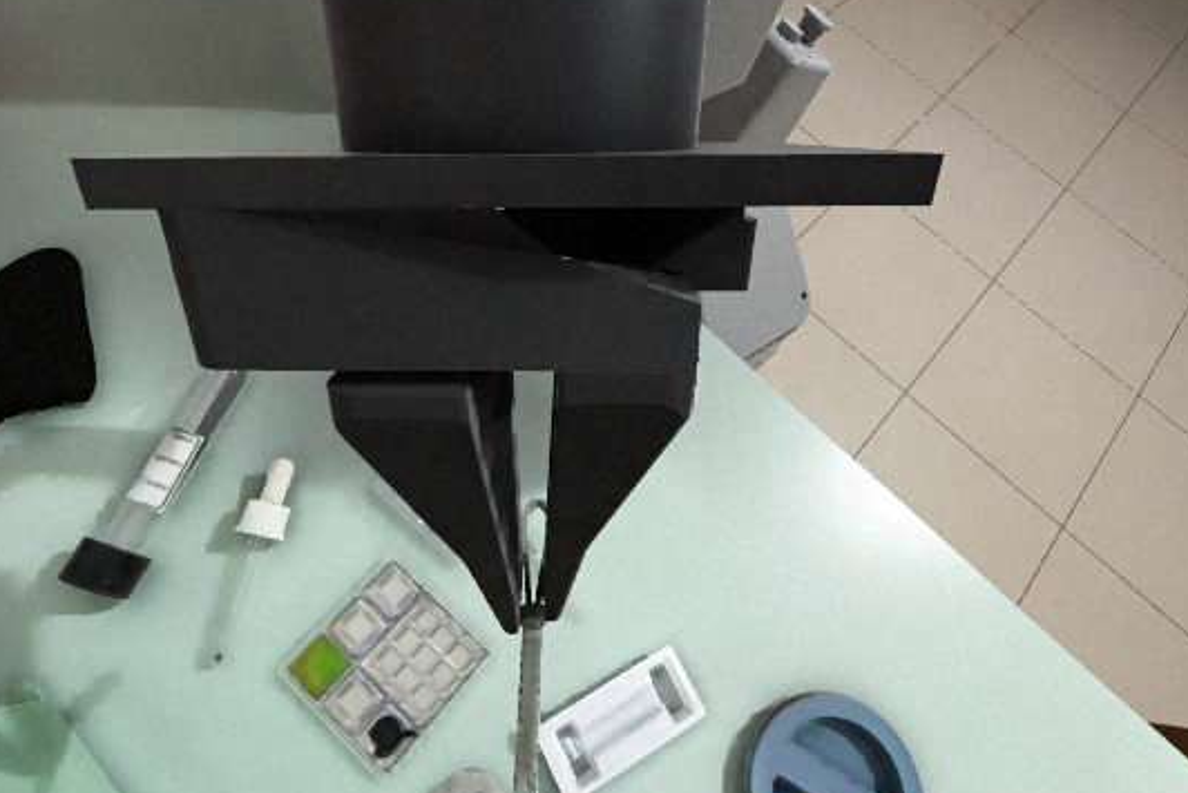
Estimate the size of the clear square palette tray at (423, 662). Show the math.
Physical span ≈ 7.6 cm
Edges: (333, 612), (442, 717)
Span in pixels = sqrt((442 - 333)^2 + (717 - 612)^2) = 151 px
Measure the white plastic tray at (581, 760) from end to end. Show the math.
Physical span ≈ 8.1 cm
Edges: (550, 768), (689, 681)
Span in pixels = sqrt((689 - 550)^2 + (768 - 681)^2) = 164 px
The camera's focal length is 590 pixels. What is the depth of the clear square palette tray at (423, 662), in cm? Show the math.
Depth = focal length * physical span / span in pixels = 590 * 7.6 / 151 = 29.7 cm
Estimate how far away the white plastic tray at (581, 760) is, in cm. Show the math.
Depth = focal length * physical span / span in pixels = 590 * 8.1 / 164 = 29.1 cm
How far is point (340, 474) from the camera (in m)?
0.328
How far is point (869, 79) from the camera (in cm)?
160.2
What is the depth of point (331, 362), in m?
0.080
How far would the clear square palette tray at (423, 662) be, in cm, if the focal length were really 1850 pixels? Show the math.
Depth = focal length * physical span / span in pixels = 1850 * 7.6 / 151 = 93.1 cm
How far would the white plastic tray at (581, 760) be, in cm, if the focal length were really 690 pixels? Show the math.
Depth = focal length * physical span / span in pixels = 690 * 8.1 / 164 = 34.1 cm
